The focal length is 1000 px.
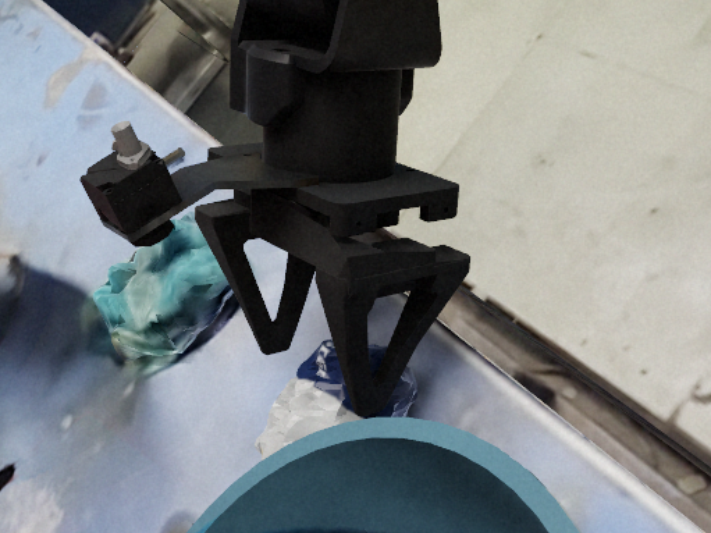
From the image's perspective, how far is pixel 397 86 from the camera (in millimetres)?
409

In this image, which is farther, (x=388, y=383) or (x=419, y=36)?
(x=388, y=383)

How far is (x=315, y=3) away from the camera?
37.5 cm

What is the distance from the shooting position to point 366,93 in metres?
0.396

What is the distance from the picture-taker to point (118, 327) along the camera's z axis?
0.604m

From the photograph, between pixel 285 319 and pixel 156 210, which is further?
pixel 285 319

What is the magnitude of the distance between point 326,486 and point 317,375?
60mm

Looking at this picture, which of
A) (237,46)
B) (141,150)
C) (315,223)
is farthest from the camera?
(237,46)

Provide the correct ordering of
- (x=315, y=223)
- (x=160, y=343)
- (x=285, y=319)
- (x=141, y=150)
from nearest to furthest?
(x=141, y=150), (x=315, y=223), (x=285, y=319), (x=160, y=343)

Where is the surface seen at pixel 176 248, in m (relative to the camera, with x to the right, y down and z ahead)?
(-0.105, -0.011, 0.596)

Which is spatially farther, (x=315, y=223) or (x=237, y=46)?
(x=237, y=46)

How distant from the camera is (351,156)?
1.320 feet

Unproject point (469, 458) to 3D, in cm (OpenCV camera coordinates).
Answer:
(3.9, 6.6, 34.0)

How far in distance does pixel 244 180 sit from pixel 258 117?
3.0 centimetres

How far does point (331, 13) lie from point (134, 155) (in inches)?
3.52

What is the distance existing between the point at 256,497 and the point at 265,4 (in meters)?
0.198

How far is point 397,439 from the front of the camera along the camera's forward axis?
36.6cm

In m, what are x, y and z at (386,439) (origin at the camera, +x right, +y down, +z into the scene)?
(0.011, 0.064, 0.369)

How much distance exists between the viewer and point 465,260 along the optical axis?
41.2cm

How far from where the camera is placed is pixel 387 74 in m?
0.400

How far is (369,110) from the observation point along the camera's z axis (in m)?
0.399

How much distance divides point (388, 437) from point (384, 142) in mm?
121

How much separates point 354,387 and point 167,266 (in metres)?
0.222
